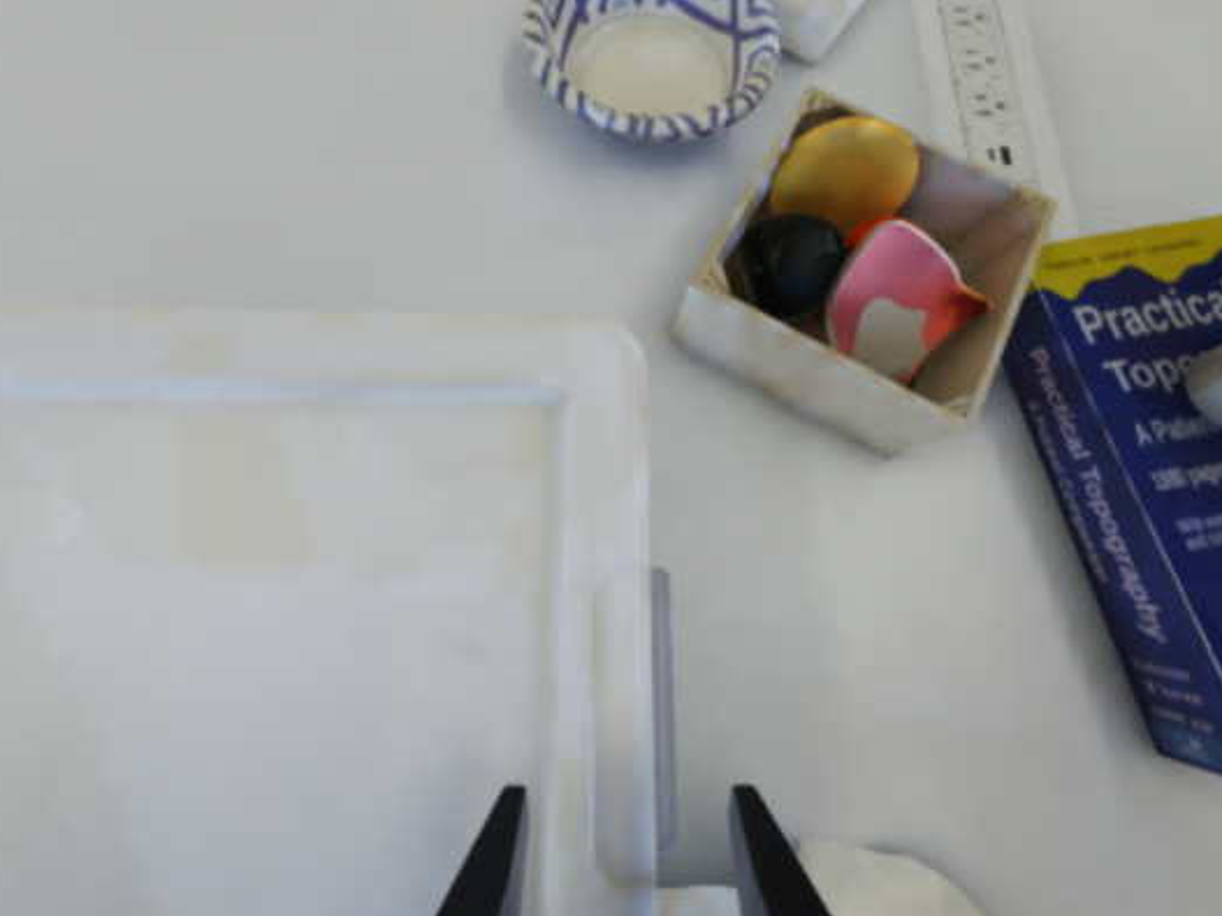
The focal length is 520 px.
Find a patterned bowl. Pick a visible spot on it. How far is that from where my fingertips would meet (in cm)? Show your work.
Where the fingertips would meet: pixel (628, 798), depth ≈ 9.9 cm
Patterned bowl: pixel (689, 17), depth ≈ 33.8 cm
Ahead = object depth - fingertip depth = 33.8 - 9.9 = 23.9 cm
Right of the fingertips ≈ 4.6 cm
Down from the fingertips ≈ -32.7 cm
Total distance = √(ahead² + right² + down²) = √(23.9² + 4.6² + (-32.7)²) = 40.8 cm
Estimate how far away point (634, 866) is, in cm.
11.4
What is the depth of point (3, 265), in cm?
28.3
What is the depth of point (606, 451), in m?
0.137
